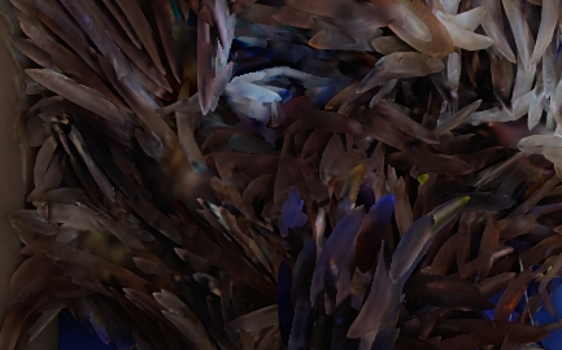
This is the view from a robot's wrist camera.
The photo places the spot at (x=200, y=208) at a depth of 15 centimetres.
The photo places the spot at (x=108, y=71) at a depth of 17 centimetres.
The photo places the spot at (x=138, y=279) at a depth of 15 centimetres.
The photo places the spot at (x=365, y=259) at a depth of 11 centimetres.
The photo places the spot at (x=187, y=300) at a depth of 15 centimetres.
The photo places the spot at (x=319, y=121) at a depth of 16 centimetres.
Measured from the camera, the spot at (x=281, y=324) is 11 centimetres away.
